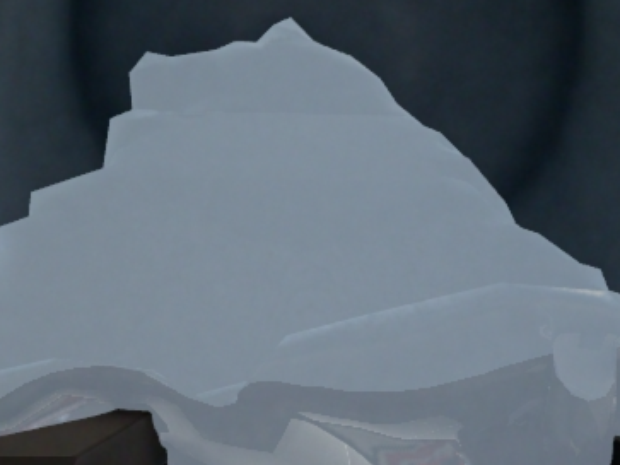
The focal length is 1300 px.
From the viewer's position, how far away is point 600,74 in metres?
0.52

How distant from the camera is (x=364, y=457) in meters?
0.18

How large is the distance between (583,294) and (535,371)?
1.8 cm

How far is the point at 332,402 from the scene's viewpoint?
0.17 m

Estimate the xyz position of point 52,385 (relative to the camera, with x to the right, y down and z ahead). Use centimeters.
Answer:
(-3.7, 2.2, 18.5)

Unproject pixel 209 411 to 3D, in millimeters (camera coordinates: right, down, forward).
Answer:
(-15, 26, 187)

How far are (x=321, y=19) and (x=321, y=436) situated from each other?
38.5 centimetres

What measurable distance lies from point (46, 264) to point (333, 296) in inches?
2.69

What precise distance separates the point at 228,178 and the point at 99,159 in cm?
20.6

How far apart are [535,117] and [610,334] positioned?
16.12 inches

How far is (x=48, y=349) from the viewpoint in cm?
26.0

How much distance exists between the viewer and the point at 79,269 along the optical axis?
301 mm

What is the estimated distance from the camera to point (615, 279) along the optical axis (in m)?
0.46

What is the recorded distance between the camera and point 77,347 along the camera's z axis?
26.1 cm

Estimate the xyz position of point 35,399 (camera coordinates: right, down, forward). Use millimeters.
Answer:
(-39, 24, 186)

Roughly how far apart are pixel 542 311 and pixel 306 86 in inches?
11.61

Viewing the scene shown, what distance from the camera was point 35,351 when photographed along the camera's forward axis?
0.26 m

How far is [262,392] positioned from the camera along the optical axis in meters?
0.18
